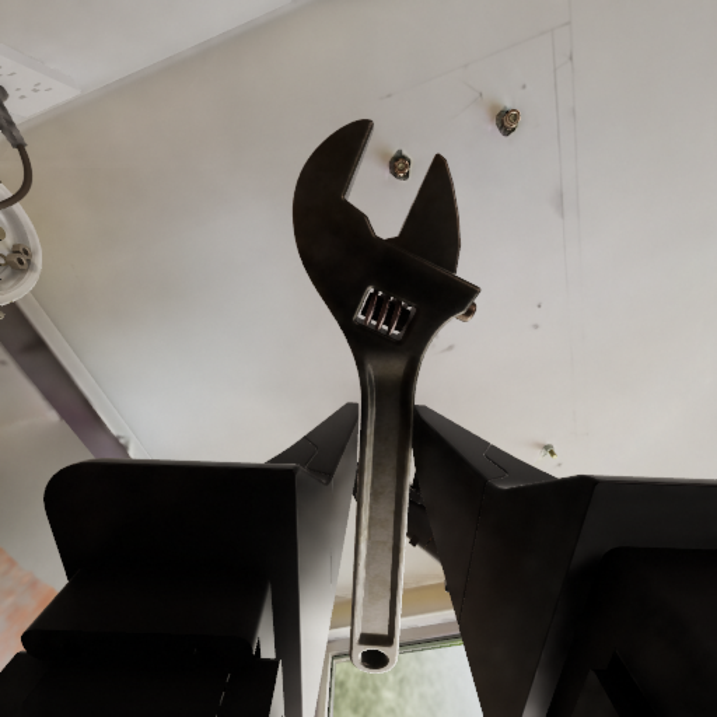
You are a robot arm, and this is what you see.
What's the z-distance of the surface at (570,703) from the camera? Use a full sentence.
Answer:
Measured from the camera, the surface at (570,703) is 4.3 centimetres away.
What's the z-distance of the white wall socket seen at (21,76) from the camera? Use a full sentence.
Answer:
Measured from the camera, the white wall socket seen at (21,76) is 29.4 centimetres away.
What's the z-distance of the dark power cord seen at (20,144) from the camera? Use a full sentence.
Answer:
Measured from the camera, the dark power cord seen at (20,144) is 30.6 centimetres away.
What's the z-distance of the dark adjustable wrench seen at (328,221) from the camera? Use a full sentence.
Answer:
Measured from the camera, the dark adjustable wrench seen at (328,221) is 8.2 centimetres away.
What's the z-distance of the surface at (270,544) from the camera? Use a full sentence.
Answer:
Measured from the camera, the surface at (270,544) is 3.9 centimetres away.
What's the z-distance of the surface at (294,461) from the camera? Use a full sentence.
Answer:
Measured from the camera, the surface at (294,461) is 6.3 centimetres away.
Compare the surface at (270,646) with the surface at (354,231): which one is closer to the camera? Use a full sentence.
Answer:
In the comparison between the surface at (270,646) and the surface at (354,231), the closer to the camera is the surface at (270,646).
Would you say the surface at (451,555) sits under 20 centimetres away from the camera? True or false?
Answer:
true
